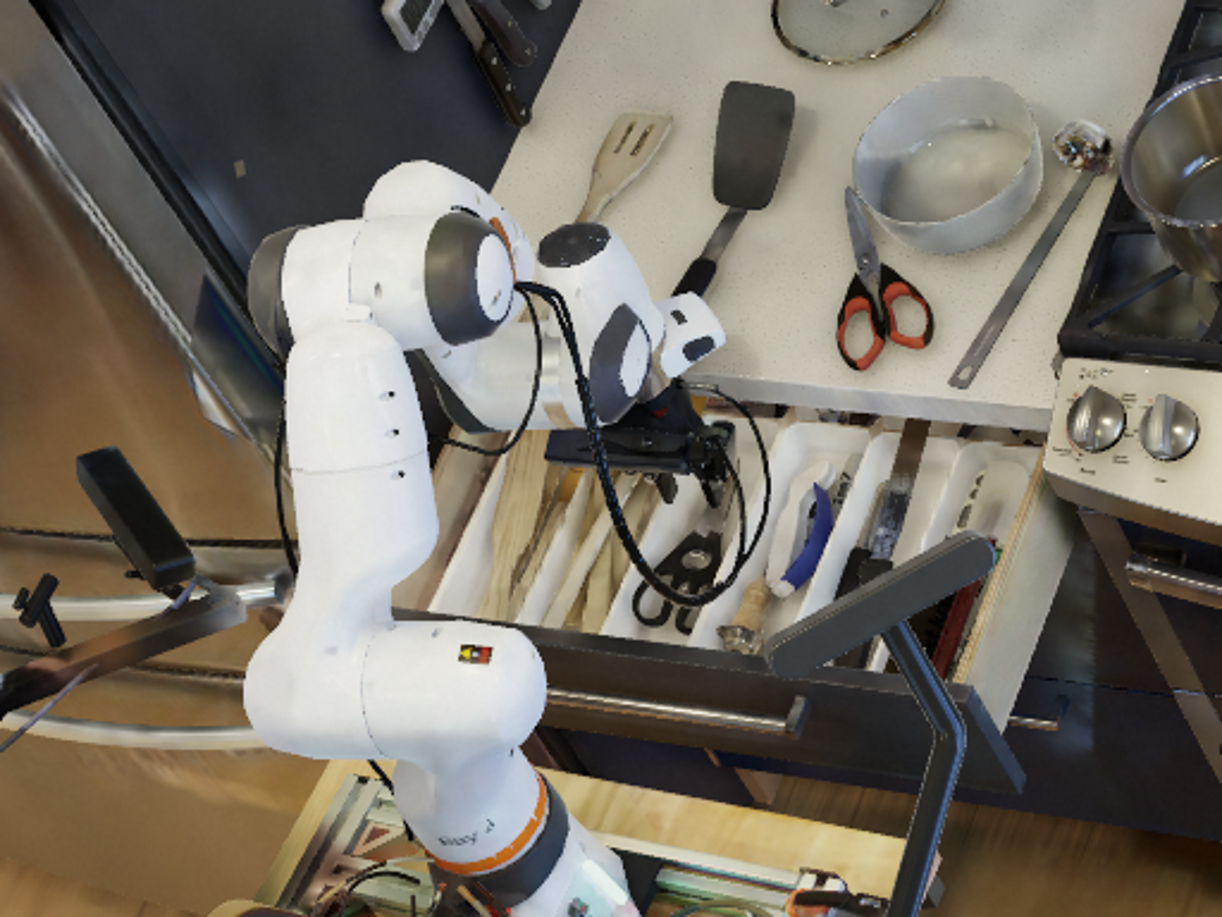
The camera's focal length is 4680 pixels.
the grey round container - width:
0.18 meters
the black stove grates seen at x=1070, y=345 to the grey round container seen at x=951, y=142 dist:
0.32 meters
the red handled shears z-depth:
4.28 meters
